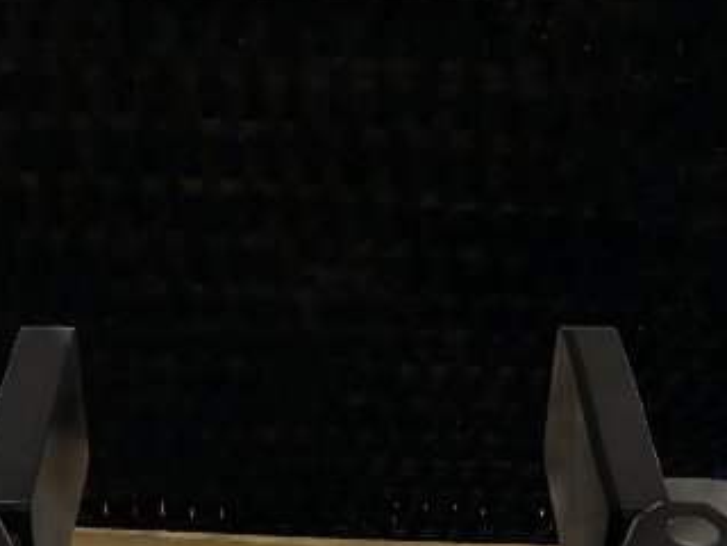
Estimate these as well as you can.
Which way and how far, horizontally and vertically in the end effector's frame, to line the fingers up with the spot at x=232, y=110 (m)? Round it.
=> The alignment correction needed for the spot at x=232, y=110 in gripper coordinates is 0.02 meters left and 0.04 meters down.
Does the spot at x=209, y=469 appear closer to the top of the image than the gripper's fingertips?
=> No.
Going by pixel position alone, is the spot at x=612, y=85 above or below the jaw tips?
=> The spot at x=612, y=85 appears above the jaw tips in the picture.
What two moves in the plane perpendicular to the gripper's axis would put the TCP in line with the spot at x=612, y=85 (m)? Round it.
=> The alignment correction needed for the spot at x=612, y=85 in the gripper frame is 0.07 meters right and 0.03 meters down.
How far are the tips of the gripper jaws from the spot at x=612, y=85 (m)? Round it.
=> Distance from the claw tips to the spot at x=612, y=85 is estimated at 0.18 meters.
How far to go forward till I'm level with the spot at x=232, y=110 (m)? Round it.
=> Along the tool axis, the spot at x=232, y=110 sits beyond the tool tip by 0.17 meters.
